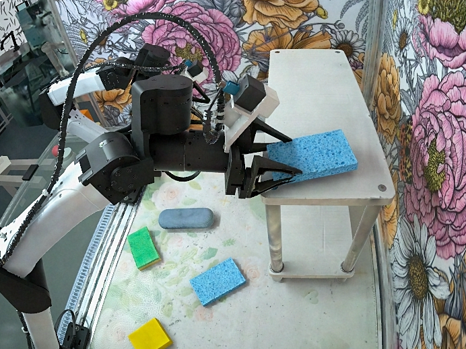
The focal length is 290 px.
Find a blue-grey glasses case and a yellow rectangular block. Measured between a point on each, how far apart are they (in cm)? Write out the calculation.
Blue-grey glasses case: at (184, 214), depth ≈ 77.7 cm
Yellow rectangular block: at (153, 329), depth ≈ 58.0 cm
Gap across the image ≈ 25.5 cm
Depth gap = 77.7 − 58.0 = 19.7 cm
Distance = √(gap across the image² + depth gap²) = √(25.5² + 19.7²) = 32.2 cm
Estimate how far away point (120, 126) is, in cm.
117.5
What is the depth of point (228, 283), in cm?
65.3
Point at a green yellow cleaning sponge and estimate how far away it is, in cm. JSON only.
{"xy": [148, 250], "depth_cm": 73.0}
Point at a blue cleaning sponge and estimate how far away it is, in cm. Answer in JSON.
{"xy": [302, 154], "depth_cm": 40.4}
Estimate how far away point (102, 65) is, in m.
0.571
